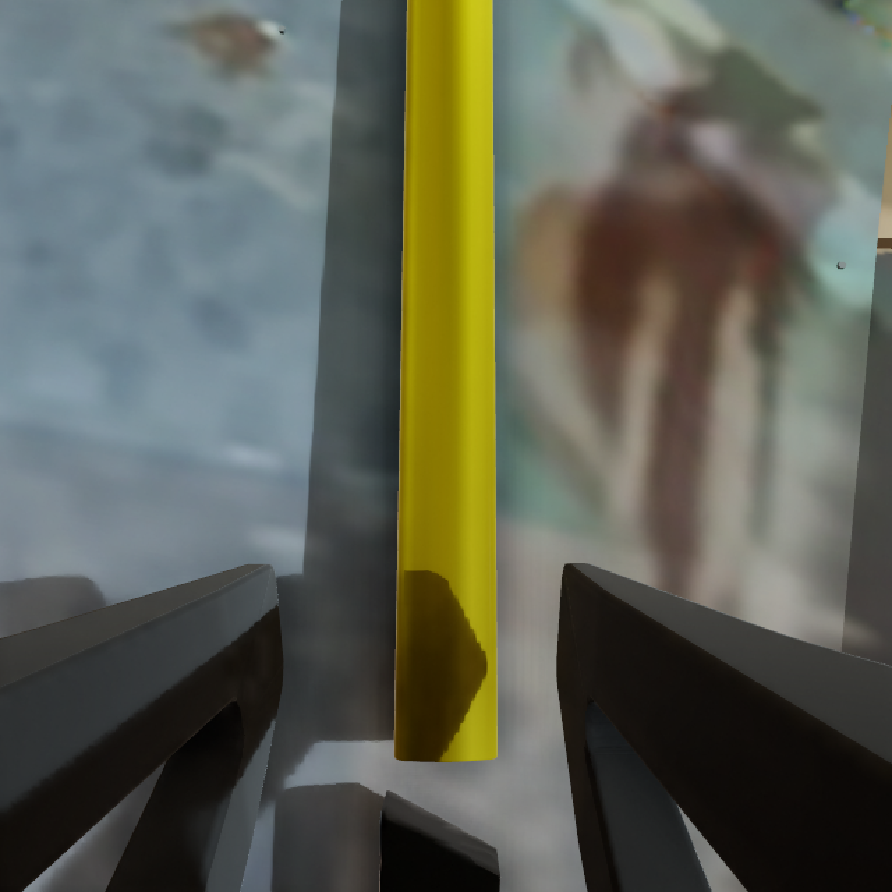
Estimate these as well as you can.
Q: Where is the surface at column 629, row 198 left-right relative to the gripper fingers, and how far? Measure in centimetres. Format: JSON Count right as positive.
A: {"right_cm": 3.1}
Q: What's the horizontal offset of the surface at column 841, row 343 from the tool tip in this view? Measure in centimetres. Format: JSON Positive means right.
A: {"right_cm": 6.1}
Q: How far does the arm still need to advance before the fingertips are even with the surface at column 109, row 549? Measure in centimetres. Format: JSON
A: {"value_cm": 2.4}
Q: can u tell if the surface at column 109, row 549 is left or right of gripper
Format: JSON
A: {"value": "left"}
